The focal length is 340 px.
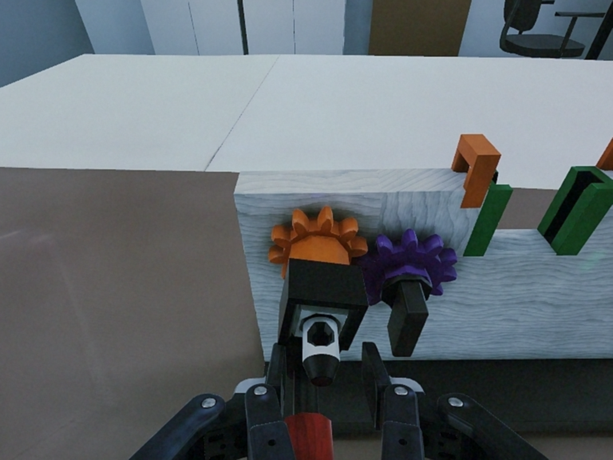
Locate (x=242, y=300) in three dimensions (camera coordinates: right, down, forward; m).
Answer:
(-0.071, 0.078, 0.372)

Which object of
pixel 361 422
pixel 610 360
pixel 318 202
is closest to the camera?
pixel 318 202

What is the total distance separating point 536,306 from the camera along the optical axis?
24.5cm

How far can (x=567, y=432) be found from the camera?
268mm

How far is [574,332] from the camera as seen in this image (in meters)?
0.267

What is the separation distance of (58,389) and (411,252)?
0.327 m

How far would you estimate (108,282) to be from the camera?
395 millimetres

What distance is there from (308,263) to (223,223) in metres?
0.336

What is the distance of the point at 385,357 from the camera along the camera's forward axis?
29.1 centimetres

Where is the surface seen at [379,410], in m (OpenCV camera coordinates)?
(0.030, 0.073, 0.137)

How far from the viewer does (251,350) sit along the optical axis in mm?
326

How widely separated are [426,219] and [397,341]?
2.84 inches

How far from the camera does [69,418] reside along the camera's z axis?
281 mm

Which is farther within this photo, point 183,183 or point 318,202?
point 183,183

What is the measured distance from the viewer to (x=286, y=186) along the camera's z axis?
18.6cm

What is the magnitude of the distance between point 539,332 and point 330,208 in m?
0.212
